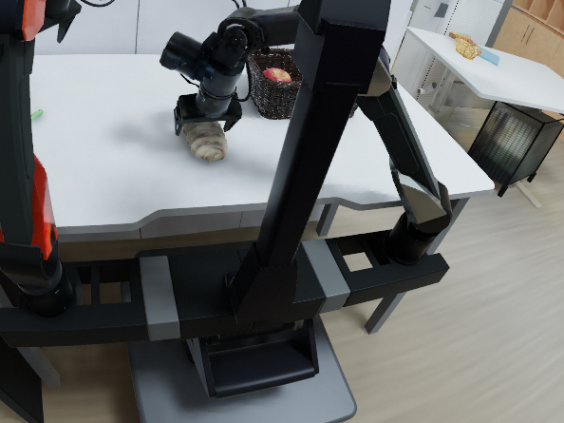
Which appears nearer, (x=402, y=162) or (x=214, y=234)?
(x=402, y=162)

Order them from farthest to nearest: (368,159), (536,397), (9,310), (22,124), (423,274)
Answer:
(536,397), (368,159), (423,274), (9,310), (22,124)

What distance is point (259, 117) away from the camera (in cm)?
85.7

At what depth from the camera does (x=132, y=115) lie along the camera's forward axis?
767 millimetres

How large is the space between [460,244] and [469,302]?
13.82 inches

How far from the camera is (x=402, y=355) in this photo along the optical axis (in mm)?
1321

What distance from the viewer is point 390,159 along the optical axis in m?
0.64

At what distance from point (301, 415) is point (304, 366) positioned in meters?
0.20

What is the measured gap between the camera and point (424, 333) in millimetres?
1402

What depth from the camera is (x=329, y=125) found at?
34.9cm

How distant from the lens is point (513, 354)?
1367 millimetres

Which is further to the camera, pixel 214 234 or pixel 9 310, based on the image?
pixel 214 234

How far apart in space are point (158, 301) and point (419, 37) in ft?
5.50

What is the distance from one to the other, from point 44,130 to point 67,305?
34.7cm

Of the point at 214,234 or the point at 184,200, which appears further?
the point at 214,234

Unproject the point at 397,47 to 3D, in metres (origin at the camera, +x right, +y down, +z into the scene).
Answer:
(0.387, -0.557, 1.228)

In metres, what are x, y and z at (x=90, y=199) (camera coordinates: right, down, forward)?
(-0.308, -0.012, 0.591)

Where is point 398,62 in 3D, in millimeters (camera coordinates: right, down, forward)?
(700, -903, 2218)

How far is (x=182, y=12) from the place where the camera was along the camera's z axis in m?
0.92

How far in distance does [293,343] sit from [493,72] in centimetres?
151.8

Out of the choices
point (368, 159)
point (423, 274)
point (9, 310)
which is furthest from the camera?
point (368, 159)

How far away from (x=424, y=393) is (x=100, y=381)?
1.04 m

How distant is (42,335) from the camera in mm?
519
